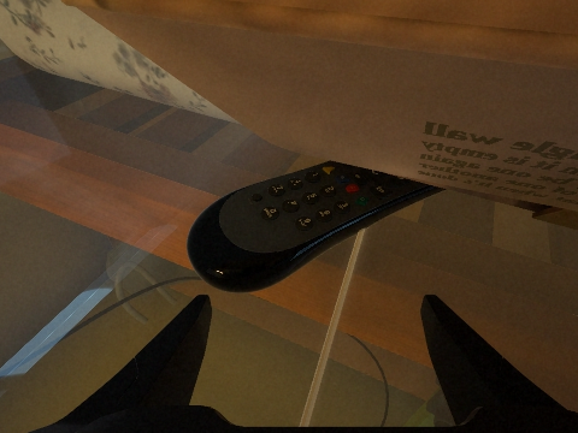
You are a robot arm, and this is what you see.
1. From this vantage point, how far off is the remote control located at x=257, y=235 in m?
0.154 meters
2. From this vantage point, how far off is point x=437, y=134 in m?
0.071 meters
3. From this vantage point, how far off is point x=311, y=199 in m?
0.169 meters
4. From this vantage point, how far off is point x=364, y=123 in m?
0.079 meters
5. From this vantage point, how far off is point x=520, y=116 in m?
0.053 meters
